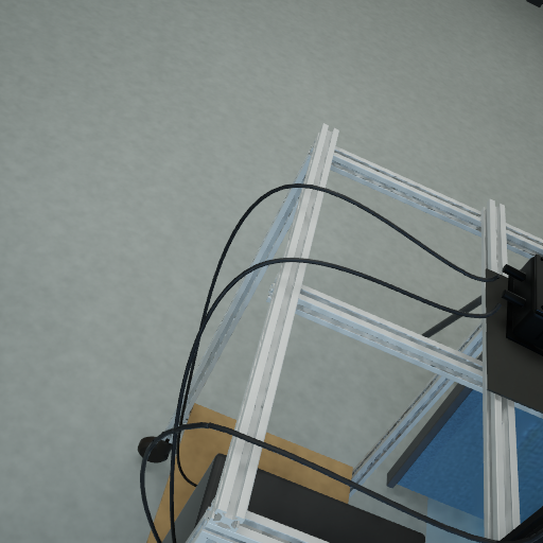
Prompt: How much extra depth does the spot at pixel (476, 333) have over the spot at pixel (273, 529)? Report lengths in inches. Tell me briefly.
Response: Something like 19.0 in.

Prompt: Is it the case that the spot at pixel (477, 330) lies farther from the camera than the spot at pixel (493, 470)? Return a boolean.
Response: true

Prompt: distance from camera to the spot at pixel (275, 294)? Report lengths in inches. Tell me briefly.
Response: About 27.3 in from the camera.

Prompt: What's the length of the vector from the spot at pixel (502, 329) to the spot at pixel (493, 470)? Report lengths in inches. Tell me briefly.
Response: Somewhere around 6.2 in.

